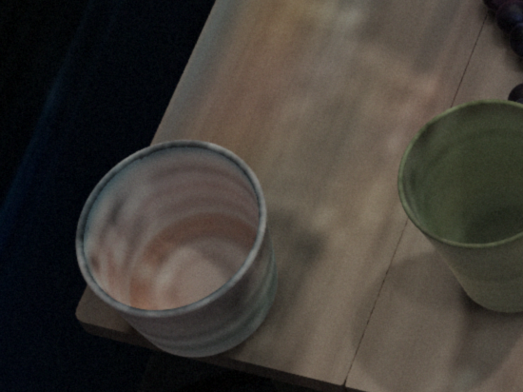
How wide is the white cup located at [199, 282], for grasping purposes? I need it in metres. Leave out the unit.
=> 0.101
In the actual world, the light green cup located at [513, 252] is how far from the white cup located at [199, 282]? I need it in metres. Leave out the unit.
=> 0.184
Where along the depth axis is the light green cup located at [513, 252], counting from the camera? I need it in metres. Leave out the unit.
=> 0.967
